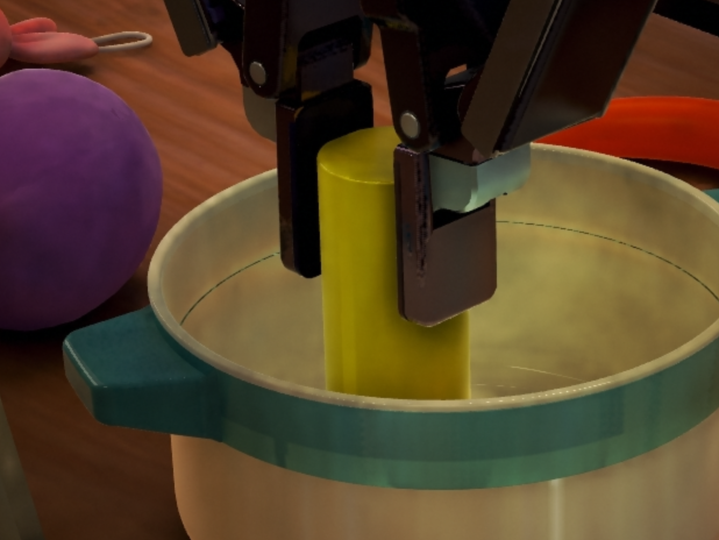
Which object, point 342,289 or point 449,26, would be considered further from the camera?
point 342,289

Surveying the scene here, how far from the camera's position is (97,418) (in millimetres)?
512

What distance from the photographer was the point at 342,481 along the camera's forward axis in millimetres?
500

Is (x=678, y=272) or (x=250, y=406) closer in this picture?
(x=250, y=406)

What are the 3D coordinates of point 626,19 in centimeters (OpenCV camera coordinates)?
(4.8, -4.5, 47.1)

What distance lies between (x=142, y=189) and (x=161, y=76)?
16.6cm

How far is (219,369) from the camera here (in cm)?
50.6

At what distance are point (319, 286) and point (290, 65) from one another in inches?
3.83

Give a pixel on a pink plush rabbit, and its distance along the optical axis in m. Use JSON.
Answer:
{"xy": [41, 34], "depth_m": 0.811}

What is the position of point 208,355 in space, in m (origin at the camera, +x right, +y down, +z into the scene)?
(-0.029, 0.016, 0.509)

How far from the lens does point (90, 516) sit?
57.6 cm

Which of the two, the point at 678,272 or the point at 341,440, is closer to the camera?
the point at 341,440

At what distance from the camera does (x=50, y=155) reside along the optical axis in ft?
2.06

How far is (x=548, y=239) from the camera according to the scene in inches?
23.64

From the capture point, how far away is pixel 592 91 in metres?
0.48

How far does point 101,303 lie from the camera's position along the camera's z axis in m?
0.66

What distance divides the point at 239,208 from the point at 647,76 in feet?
0.79

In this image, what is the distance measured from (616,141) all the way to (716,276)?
16.7 cm
